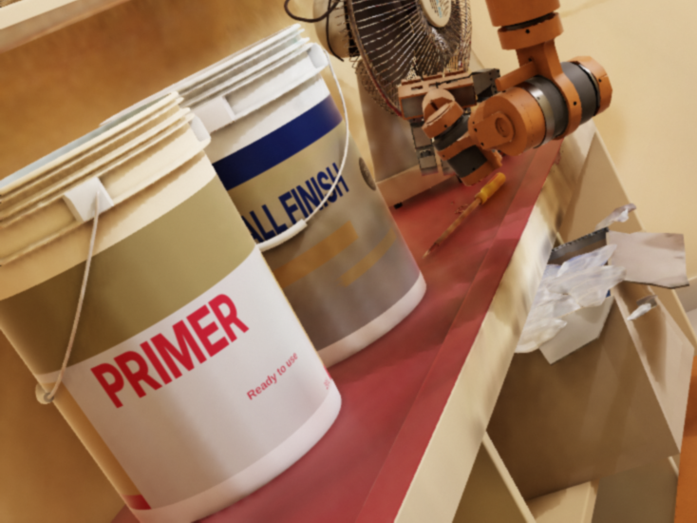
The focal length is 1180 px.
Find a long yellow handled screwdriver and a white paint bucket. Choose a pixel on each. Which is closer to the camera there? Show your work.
Long yellow handled screwdriver: at (494, 182), depth ~ 196.1 cm
White paint bucket: at (162, 330), depth ~ 121.2 cm
Depths: 121.2 < 196.1
Answer: white paint bucket
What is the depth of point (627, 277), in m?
1.531
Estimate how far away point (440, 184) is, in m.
2.225
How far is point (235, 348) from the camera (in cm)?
125.1
